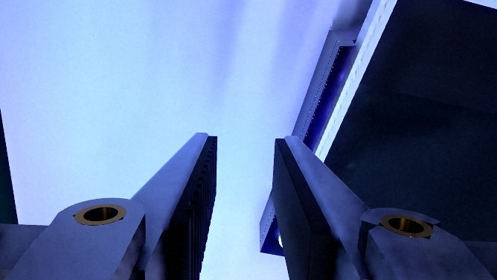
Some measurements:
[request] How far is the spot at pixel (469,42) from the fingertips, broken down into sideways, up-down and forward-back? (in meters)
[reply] right by 0.091 / up by 0.041 / forward by 0.039
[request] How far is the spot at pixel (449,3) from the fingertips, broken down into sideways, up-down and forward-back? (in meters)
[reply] right by 0.078 / up by 0.055 / forward by 0.034
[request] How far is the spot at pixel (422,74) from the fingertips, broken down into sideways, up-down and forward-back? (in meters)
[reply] right by 0.076 / up by 0.028 / forward by 0.043
